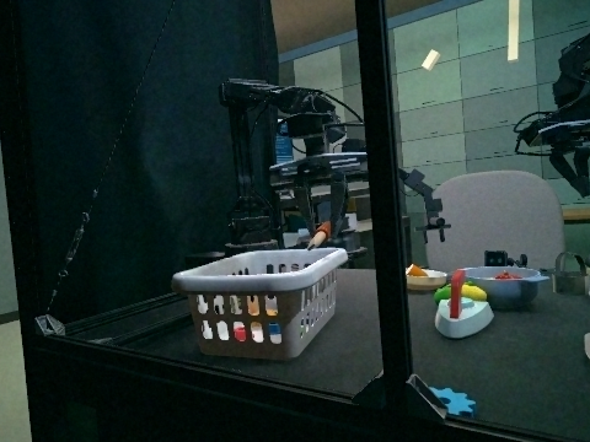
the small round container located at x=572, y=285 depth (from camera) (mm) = 746
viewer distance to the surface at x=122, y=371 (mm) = 527
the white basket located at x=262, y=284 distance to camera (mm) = 491
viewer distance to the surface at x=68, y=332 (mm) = 699
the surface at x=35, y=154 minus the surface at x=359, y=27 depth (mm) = 344
